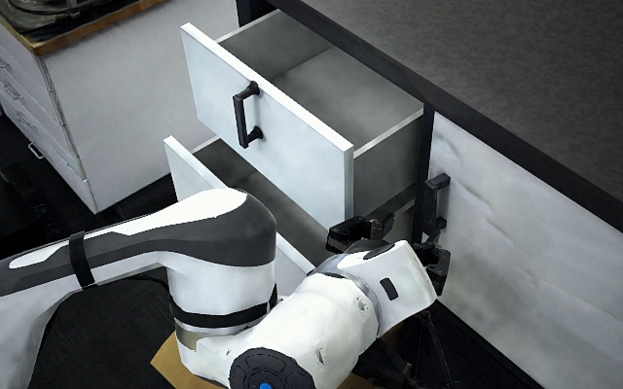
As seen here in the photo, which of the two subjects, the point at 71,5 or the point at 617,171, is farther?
the point at 71,5

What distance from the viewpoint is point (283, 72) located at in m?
1.153

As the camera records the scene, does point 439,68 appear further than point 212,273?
Yes

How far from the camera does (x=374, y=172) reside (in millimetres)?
909

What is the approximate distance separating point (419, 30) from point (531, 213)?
0.257 meters

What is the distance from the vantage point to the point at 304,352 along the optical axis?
1.951 ft

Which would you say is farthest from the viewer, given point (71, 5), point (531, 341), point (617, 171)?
point (71, 5)

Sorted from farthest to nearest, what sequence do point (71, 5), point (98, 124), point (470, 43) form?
1. point (98, 124)
2. point (71, 5)
3. point (470, 43)

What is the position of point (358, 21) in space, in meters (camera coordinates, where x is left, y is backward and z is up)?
(-0.058, -0.912, 0.211)

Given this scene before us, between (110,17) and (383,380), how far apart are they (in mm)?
1889

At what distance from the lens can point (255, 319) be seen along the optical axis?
0.658 metres

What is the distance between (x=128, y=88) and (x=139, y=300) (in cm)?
74.4

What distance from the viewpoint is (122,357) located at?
8.069 ft

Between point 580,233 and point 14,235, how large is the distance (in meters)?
2.139

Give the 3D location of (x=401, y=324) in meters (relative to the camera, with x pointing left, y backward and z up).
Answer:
(-0.154, -1.272, -0.222)

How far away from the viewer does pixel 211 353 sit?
0.641 meters

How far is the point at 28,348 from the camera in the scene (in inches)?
24.48

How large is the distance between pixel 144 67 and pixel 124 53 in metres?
0.105

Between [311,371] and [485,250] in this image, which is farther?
[485,250]

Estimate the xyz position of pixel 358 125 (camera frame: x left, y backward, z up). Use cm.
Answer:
(-6.7, -106.5, 9.8)

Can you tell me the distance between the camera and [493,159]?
0.820 metres

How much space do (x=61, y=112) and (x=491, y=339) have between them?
1.866 meters

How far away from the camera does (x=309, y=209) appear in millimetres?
965
